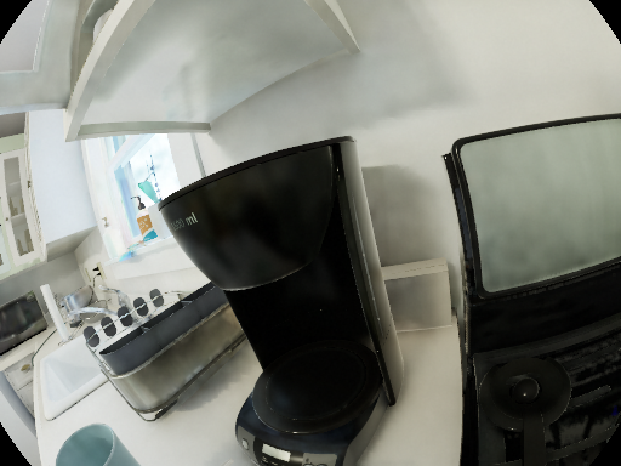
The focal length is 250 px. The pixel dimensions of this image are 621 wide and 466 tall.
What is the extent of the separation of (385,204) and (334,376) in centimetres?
27.5

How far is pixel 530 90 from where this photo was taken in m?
0.237

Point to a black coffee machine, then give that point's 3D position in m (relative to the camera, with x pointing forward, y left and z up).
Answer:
(325, 319), at (0.358, -0.023, -0.129)

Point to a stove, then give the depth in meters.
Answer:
[545,346], 0.180 meters

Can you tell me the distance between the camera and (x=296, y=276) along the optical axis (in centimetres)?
34.9

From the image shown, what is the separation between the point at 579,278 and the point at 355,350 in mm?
319

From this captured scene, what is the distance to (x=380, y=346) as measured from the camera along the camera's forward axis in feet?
0.758

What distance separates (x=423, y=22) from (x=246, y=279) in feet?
1.482

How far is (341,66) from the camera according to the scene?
1.170 ft

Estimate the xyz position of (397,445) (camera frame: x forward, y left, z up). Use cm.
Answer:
(18.8, -9.3, -22.7)

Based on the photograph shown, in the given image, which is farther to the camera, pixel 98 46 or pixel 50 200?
pixel 50 200

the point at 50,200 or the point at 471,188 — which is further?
the point at 50,200

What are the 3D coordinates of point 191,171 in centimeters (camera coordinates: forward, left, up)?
(54.6, 28.8, 14.8)

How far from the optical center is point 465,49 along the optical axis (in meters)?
0.264

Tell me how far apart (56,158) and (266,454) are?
150.8 cm

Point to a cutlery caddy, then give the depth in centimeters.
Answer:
(183, 318), 35.6 centimeters

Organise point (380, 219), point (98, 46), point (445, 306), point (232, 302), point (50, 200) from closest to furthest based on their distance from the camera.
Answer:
1. point (98, 46)
2. point (232, 302)
3. point (445, 306)
4. point (380, 219)
5. point (50, 200)

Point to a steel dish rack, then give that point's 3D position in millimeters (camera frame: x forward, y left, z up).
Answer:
[165, 373], at (292, 218, -211)

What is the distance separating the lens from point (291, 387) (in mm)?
272

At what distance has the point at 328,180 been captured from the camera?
7.74 inches

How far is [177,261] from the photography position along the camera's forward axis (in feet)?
2.255
